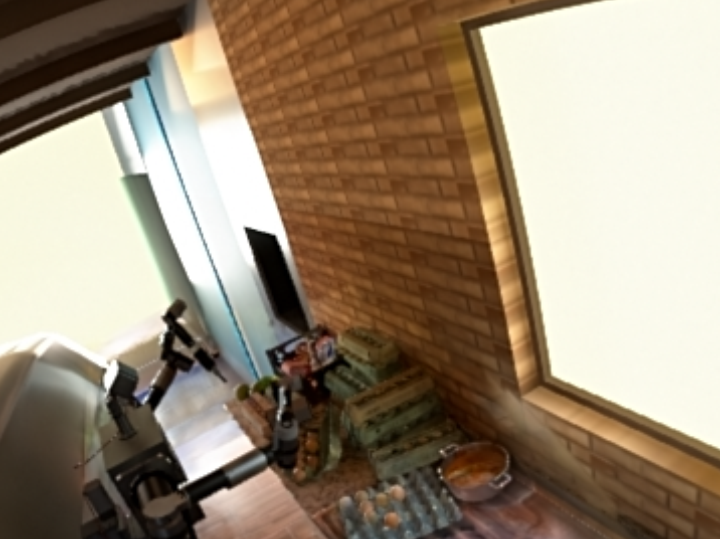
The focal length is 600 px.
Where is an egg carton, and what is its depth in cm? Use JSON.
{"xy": [391, 461], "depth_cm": 177.3}
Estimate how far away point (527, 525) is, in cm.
148.5
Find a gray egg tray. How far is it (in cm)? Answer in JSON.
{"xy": [423, 489], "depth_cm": 165.3}
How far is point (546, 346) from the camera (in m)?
1.482
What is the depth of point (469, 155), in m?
1.249
